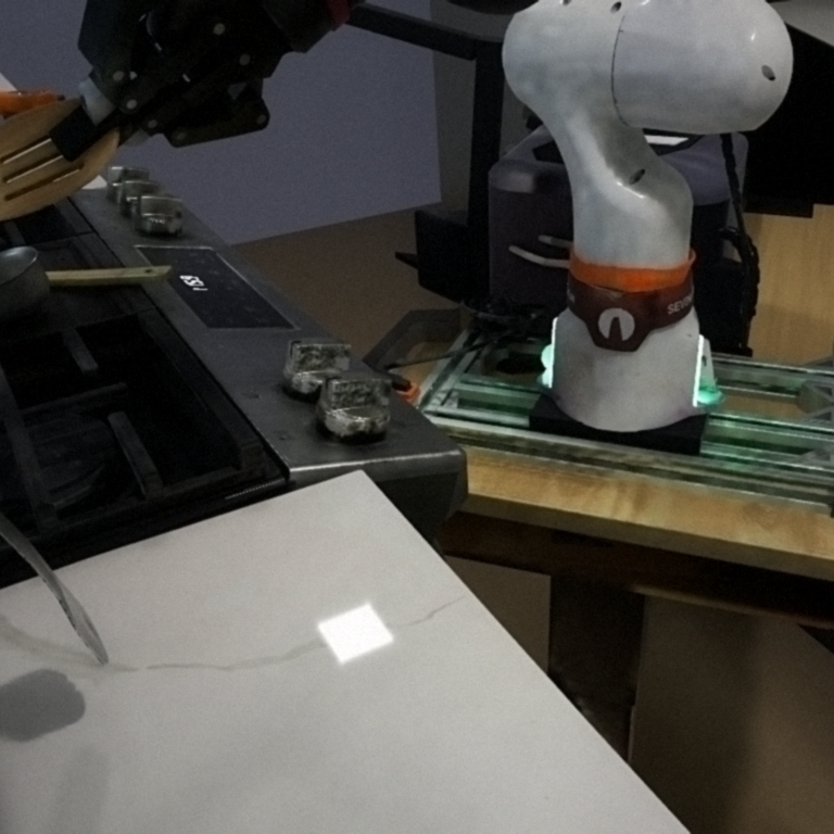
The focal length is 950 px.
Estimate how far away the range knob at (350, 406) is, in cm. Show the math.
True span ≈ 5.2 cm
Edge pixels: (317, 403), (390, 411)
Span in the image = √((390 − 317)² + (411 − 403)²) = 73 px
Distance = focal length × true span / span in the image = 950 × 5.2 / 73 = 67.7 cm
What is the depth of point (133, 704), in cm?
45.1
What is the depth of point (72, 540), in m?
0.554
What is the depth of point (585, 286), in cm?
89.5
